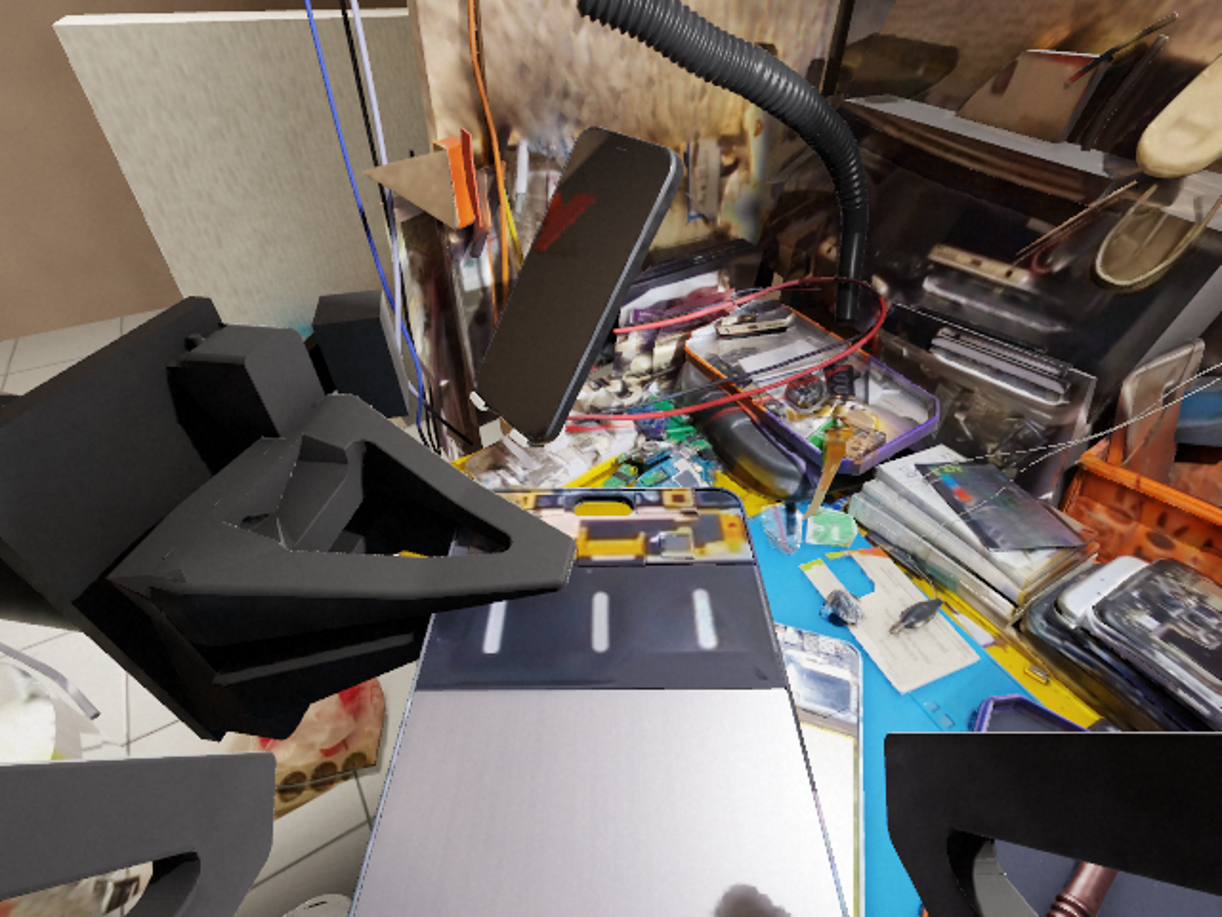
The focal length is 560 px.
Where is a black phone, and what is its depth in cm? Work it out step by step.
Pixel: (575, 308)
Edge pixels: (504, 419), (639, 139)
Span in pixels = √((639 - 504)² + (419 - 139)²) = 311 px
True span ≈ 17.3 cm
Depth = focal length × true span / span in pixels = 560 × 17.3 / 311 = 31.2 cm
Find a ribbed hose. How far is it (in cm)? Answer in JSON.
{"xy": [793, 94], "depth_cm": 28.2}
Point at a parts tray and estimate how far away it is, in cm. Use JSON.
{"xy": [890, 409], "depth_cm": 36.8}
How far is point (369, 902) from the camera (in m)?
0.087
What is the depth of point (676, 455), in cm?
39.8
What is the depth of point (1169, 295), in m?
0.275
